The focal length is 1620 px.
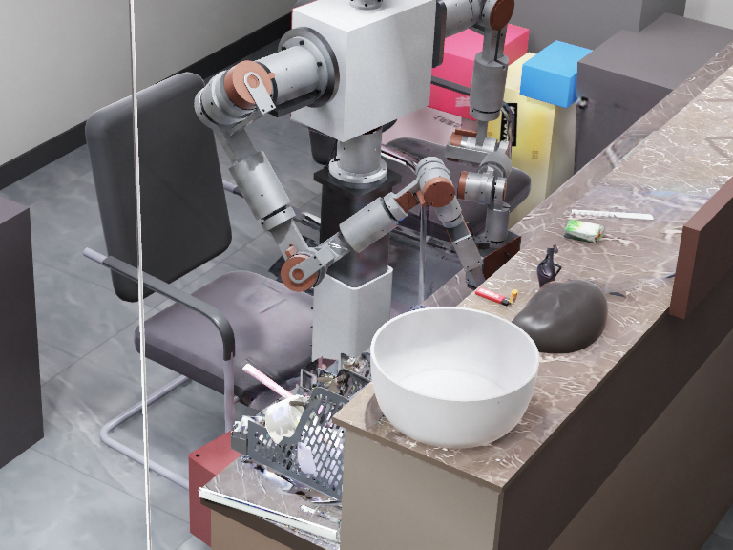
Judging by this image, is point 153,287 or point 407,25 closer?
point 407,25

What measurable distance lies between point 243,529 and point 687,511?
135.1 centimetres

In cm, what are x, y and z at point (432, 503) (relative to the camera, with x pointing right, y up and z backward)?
(12.1, -41.8, -297.0)

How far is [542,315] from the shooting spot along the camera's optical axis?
10.652ft

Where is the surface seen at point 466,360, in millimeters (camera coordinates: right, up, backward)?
(193, -165, -3151)

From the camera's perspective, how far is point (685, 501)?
13.428ft

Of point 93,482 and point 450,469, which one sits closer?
point 450,469

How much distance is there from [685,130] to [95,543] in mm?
1884

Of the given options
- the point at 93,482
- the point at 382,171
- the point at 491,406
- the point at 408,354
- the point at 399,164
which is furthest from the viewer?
the point at 399,164

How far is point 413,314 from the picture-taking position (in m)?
3.101

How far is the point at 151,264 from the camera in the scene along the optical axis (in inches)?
176.00

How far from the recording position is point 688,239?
3307 millimetres

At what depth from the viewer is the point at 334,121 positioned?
11.579 feet

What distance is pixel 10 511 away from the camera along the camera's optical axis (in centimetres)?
441.9

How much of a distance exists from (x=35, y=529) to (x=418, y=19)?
178.6cm

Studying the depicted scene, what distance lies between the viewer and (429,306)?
13.044 feet

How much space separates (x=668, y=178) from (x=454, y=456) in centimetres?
125.5
